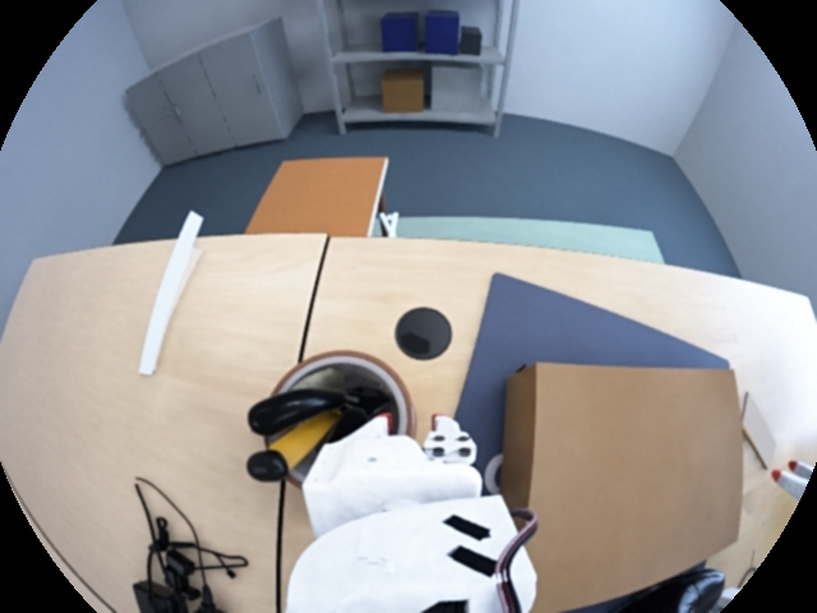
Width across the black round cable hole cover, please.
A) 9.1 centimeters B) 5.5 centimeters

B

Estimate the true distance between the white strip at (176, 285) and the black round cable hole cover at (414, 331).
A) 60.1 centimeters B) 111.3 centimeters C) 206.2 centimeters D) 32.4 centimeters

D

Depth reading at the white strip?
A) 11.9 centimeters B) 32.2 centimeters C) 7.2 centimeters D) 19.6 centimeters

B

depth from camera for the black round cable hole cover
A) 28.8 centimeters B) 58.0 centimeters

A

